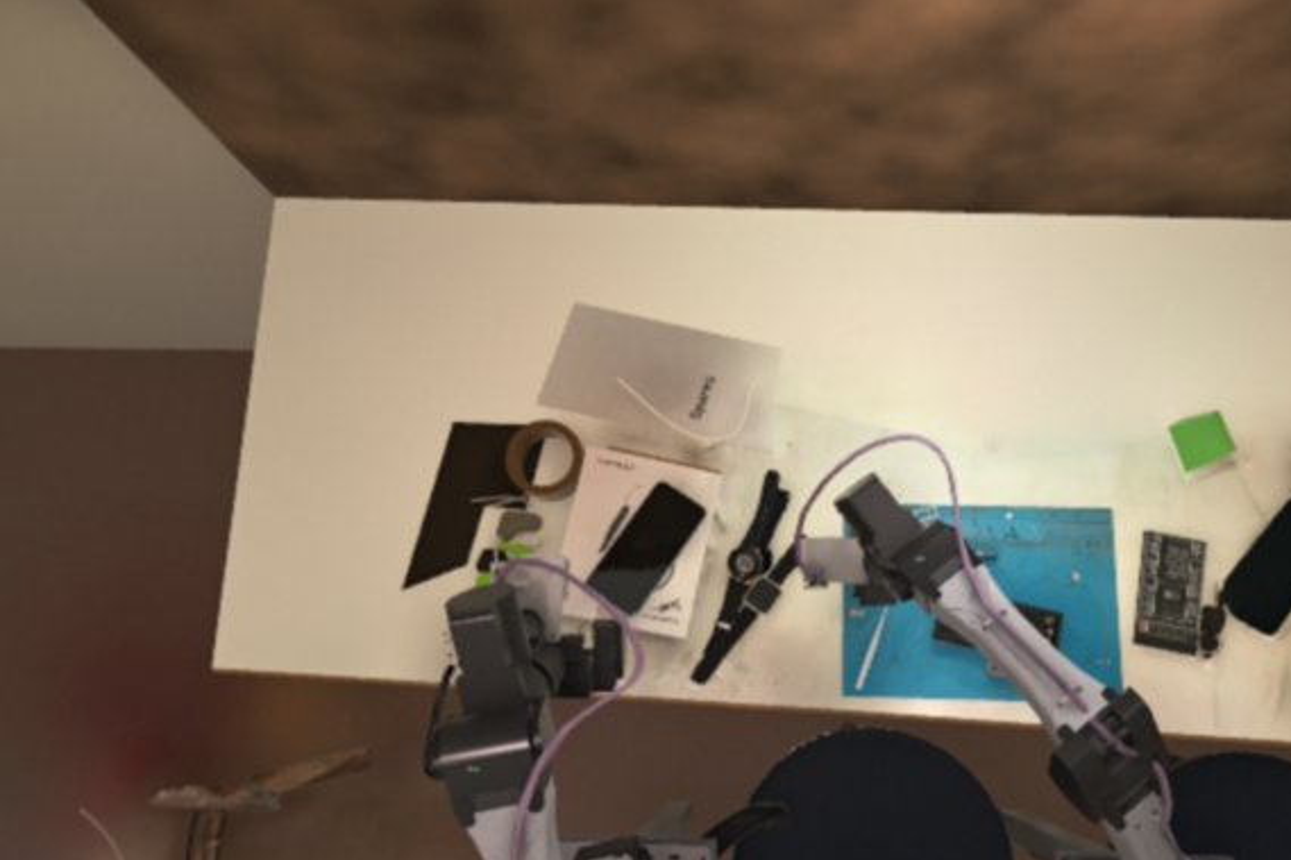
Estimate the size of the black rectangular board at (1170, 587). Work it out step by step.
Physical span ≈ 14.7 cm
Edges: (1164, 651), (1175, 536)
Span in the image = √((1175 - 1164)² + (651 - 536)²) = 116 px
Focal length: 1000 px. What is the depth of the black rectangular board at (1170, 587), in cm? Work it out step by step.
Depth = focal length · physical span / span in the image = 1000 · 14.7 / 116 = 126.7 cm
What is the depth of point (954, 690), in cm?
125.2
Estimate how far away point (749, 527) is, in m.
1.294
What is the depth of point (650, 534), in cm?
124.8
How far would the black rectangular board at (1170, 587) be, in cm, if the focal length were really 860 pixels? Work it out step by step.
Depth = focal length · physical span / span in the image = 860 · 14.7 / 116 = 109.0 cm
